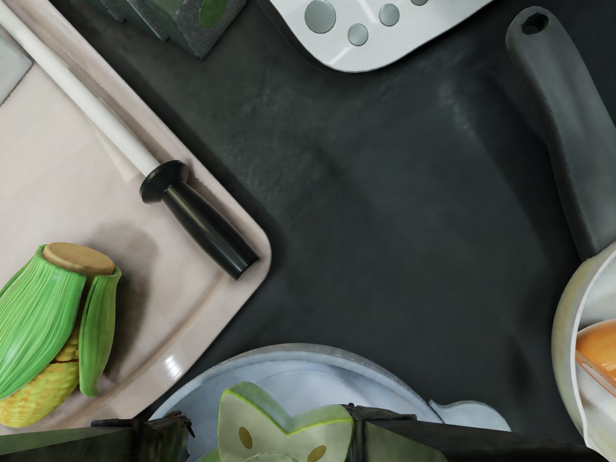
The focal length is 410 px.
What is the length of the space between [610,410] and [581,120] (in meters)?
0.121

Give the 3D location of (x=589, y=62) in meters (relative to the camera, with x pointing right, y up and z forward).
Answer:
(0.127, 0.076, 0.183)

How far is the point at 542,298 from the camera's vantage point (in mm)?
179

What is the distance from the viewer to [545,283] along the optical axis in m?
0.179

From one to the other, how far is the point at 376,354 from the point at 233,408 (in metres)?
0.099

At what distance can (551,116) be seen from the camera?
149 mm

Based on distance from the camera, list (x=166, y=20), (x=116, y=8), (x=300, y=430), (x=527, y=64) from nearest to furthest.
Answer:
(x=300, y=430) → (x=527, y=64) → (x=166, y=20) → (x=116, y=8)

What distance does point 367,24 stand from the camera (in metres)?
0.164

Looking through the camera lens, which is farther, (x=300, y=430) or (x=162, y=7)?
(x=162, y=7)

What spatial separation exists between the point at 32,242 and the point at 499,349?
222 millimetres

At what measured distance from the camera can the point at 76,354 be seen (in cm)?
16.3

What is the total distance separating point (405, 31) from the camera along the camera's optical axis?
6.51 inches

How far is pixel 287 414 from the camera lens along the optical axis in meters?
0.115

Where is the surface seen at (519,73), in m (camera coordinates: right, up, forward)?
(0.080, 0.059, 0.153)

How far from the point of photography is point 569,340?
14.8 cm

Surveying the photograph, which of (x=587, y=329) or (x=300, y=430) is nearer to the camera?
(x=300, y=430)

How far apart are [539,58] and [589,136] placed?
0.034 metres
